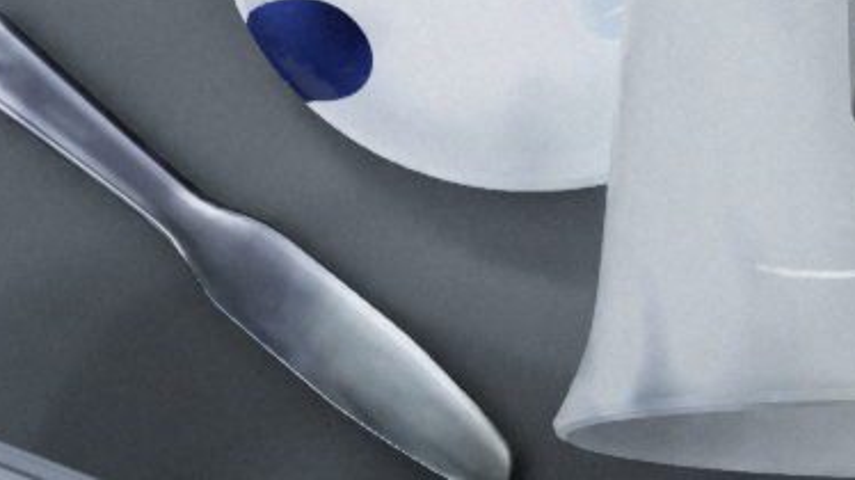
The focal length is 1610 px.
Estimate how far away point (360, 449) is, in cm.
32.7
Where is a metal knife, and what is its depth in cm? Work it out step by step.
Location: (85, 133)
Endpoints: (201, 286), (257, 219)
Apparent span = √((257 − 201)² + (286 − 219)²) = 87 px
Real span ≈ 1.8 cm
Depth = focal length × real span ÷ apparent span = 1610 × 1.8 ÷ 87 = 33.3 cm
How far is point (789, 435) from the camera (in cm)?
24.0
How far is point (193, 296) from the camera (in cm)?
33.7
